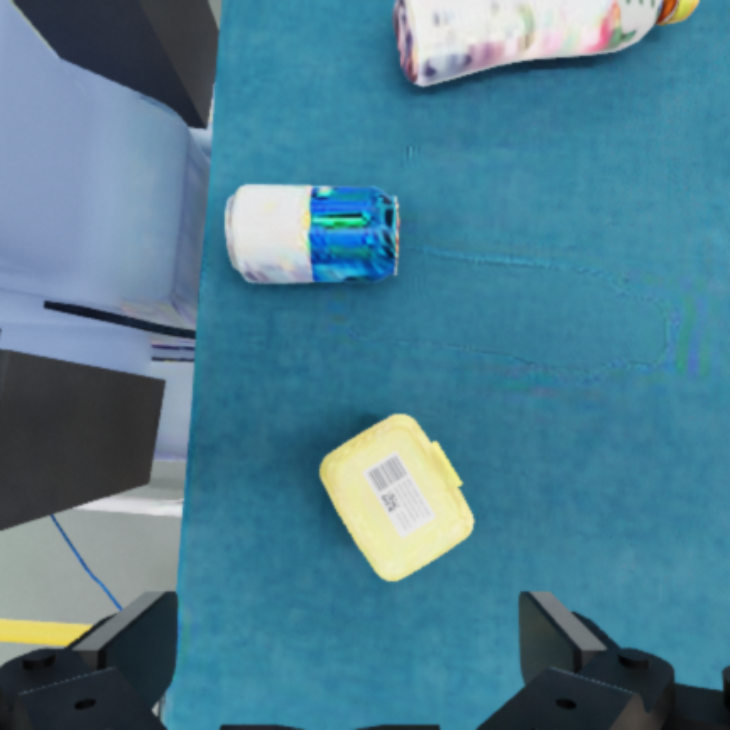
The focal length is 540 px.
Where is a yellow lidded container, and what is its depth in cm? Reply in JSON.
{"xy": [423, 507], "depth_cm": 33.3}
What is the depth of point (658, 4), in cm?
38.7
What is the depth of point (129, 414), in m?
0.634
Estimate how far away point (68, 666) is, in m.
0.091
